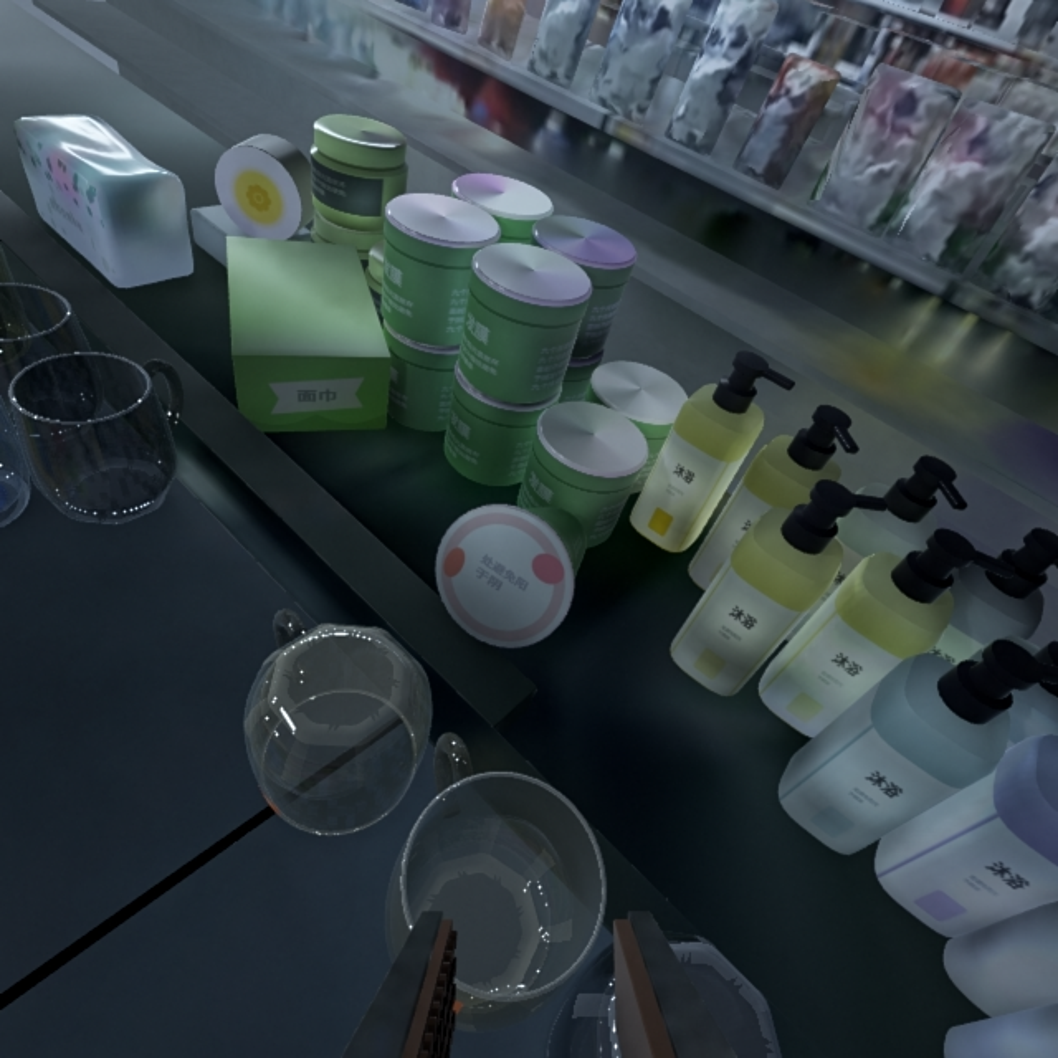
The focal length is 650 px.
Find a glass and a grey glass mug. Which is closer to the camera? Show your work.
Glass: pixel (490, 847), depth ≈ 34.6 cm
Grey glass mug: pixel (86, 433), depth ≈ 38.4 cm
Compare the depths: 34.6 < 38.4
Closer: glass
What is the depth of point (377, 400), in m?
0.599
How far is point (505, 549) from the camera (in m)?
0.421
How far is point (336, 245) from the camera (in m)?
0.690
